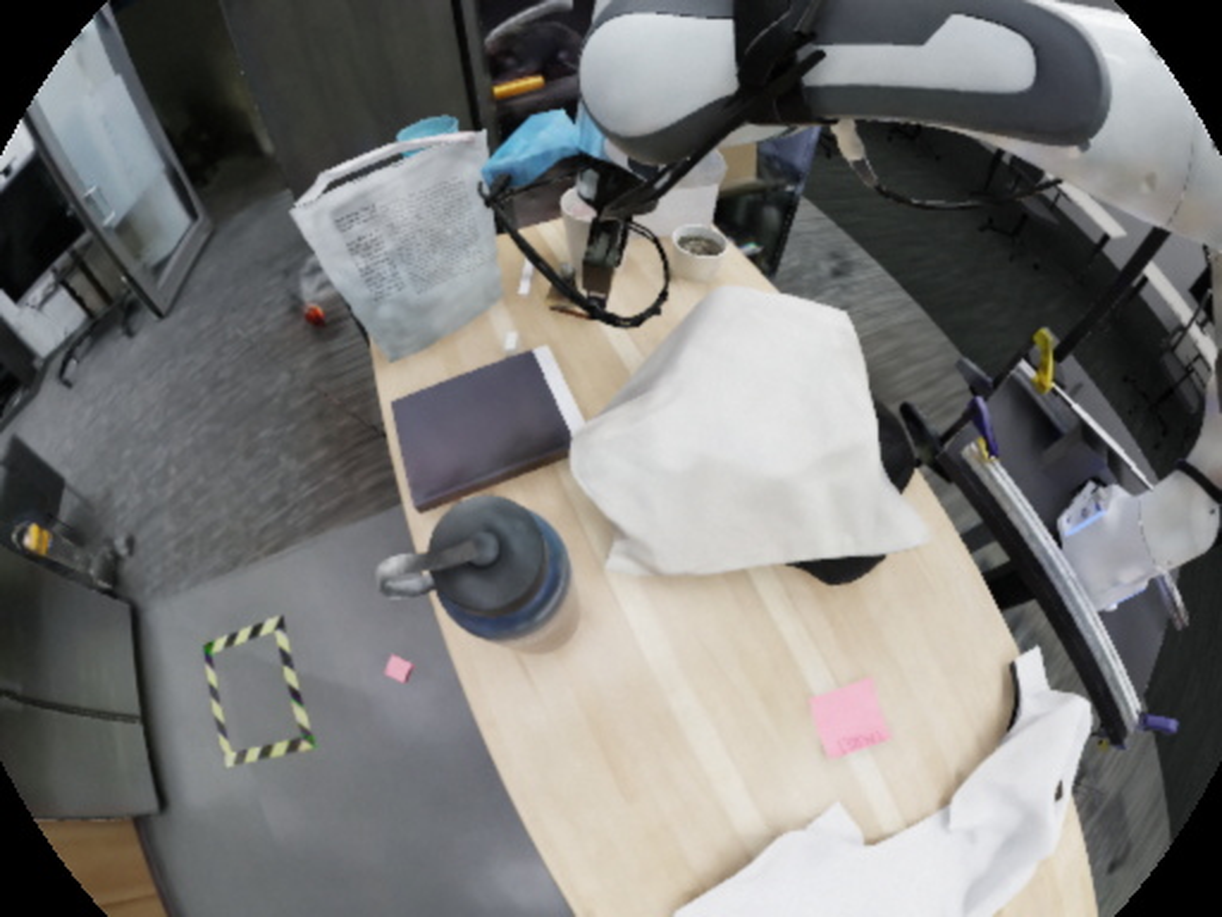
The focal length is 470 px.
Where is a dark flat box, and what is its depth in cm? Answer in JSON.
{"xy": [502, 409], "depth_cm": 52.3}
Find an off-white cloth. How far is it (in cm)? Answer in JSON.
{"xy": [712, 411], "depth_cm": 38.2}
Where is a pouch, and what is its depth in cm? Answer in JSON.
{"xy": [416, 263], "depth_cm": 48.4}
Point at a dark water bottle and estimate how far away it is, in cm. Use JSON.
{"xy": [473, 571], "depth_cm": 24.7}
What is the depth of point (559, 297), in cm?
62.5
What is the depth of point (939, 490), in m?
1.607
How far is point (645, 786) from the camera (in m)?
0.361
